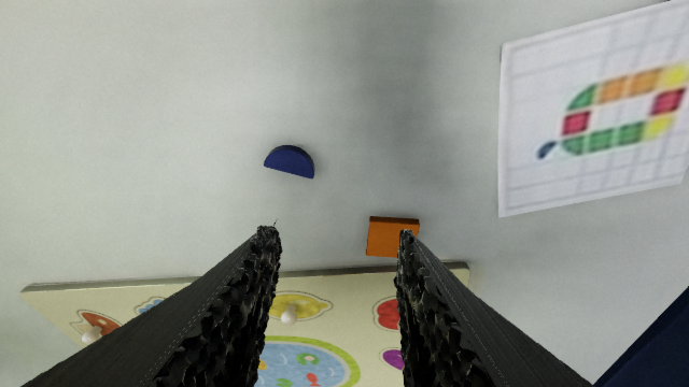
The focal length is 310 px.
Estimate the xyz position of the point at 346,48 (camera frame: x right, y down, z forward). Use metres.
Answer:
(0.001, -0.054, 0.115)

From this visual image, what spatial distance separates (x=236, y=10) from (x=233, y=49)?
0.014 m

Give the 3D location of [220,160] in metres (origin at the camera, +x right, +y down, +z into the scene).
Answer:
(-0.059, -0.016, 0.146)

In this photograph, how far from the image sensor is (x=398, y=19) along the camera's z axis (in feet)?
0.356

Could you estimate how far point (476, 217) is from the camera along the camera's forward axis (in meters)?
0.160

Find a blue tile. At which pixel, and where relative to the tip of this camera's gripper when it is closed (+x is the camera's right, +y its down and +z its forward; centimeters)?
(295, 157), offset (-2.0, -3.3, 3.7)

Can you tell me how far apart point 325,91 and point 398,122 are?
0.033m

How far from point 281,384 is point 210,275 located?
263 mm

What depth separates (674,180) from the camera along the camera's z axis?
13.7cm

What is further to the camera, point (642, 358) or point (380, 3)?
point (642, 358)

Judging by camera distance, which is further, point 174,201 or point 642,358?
point 642,358

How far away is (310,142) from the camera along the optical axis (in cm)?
13.8

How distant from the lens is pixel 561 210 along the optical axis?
0.154 m

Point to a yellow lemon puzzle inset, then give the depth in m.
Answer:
(294, 301), 0.201 m

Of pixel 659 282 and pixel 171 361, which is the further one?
pixel 659 282

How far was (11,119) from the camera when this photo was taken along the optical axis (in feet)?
0.456

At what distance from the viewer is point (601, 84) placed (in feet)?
0.385

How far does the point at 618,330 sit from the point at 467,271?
0.440 feet

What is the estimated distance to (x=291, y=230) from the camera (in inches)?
6.75
